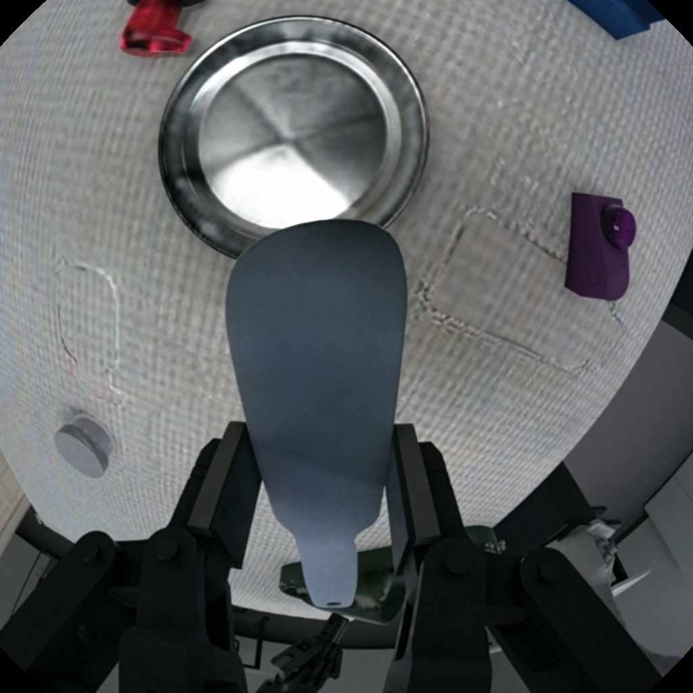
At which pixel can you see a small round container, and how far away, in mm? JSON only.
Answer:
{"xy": [83, 419], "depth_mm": 217}

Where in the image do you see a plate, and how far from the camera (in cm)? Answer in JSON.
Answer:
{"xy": [304, 154], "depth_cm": 14.3}

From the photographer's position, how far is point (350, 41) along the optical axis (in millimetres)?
107

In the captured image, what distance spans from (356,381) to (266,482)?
46 millimetres

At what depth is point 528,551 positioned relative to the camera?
15.12 inches

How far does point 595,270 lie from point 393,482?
0.174 meters

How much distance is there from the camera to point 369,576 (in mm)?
287

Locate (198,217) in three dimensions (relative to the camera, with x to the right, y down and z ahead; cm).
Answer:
(-8.0, -7.0, 14.8)

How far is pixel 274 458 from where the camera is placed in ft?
0.266

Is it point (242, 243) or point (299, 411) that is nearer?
point (299, 411)

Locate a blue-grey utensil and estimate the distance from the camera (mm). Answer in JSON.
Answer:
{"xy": [298, 411], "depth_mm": 73}

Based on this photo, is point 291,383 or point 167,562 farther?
point 291,383

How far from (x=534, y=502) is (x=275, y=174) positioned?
579mm

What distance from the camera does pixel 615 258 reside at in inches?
5.21

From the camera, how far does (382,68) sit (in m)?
0.116

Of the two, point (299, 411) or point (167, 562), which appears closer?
point (167, 562)

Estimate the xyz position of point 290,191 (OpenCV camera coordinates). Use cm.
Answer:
(-3.0, -8.2, 15.2)

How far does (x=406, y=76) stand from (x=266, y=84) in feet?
0.237

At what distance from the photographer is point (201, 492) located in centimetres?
6.1

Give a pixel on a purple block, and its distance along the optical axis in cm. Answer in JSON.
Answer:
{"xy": [600, 276], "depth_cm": 14.1}

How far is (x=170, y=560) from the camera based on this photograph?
4.4cm
